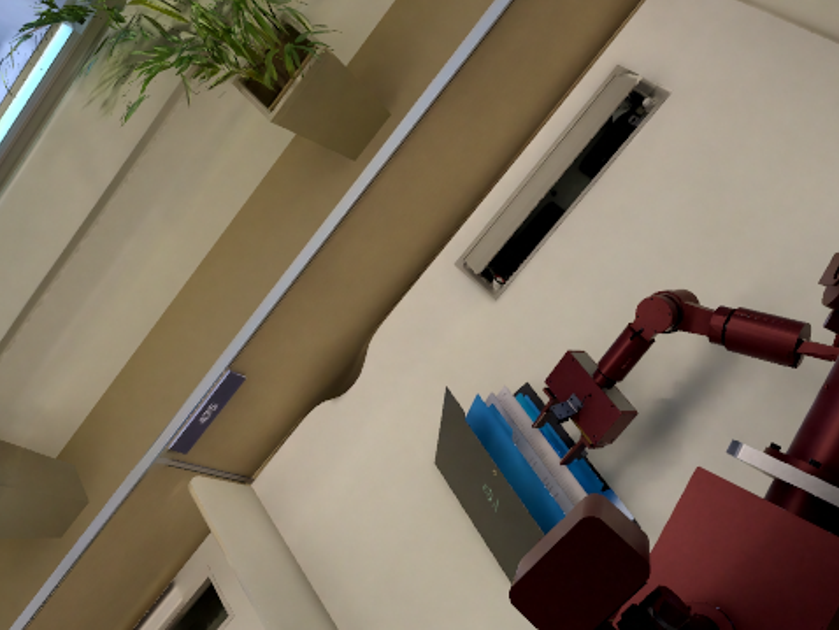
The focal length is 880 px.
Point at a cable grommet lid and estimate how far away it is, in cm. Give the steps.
Location: (609, 95)
Edge pixels: (470, 268), (631, 74)
Apparent size = sqrt((631 - 470)^2 + (268 - 74)^2) = 252 px
Physical size ≈ 47.0 cm
Distance from the camera = focal length * physical size / apparent size = 880 * 47.0 / 252 = 164.1 cm
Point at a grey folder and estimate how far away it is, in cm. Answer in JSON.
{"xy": [481, 486], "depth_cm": 152.7}
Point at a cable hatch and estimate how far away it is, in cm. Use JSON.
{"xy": [613, 148], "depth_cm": 176.8}
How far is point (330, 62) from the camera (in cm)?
283.4
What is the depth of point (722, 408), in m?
1.41
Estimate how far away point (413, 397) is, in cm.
180.3
